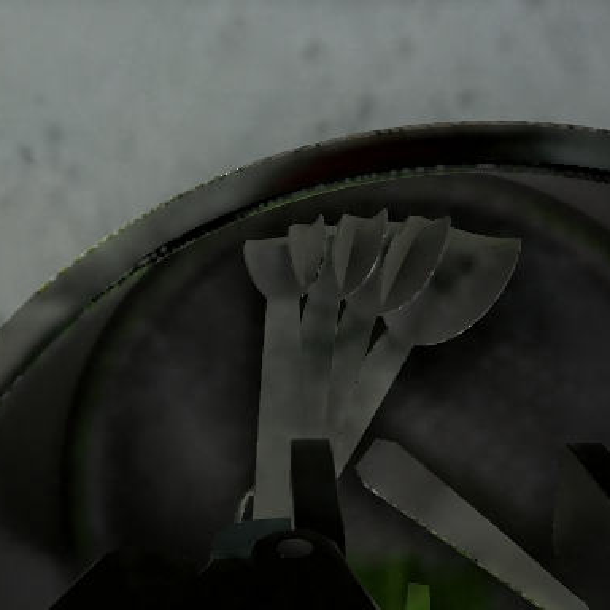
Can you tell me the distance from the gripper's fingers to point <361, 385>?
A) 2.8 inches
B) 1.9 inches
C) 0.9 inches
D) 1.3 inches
B
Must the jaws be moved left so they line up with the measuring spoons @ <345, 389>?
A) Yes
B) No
A
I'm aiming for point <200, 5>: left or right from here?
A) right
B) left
B
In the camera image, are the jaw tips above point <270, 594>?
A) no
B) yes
B
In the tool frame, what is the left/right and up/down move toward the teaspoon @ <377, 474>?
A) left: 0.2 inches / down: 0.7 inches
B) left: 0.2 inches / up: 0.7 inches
A
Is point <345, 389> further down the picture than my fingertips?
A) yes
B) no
B
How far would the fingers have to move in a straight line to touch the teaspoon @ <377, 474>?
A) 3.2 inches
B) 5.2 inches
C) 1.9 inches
C
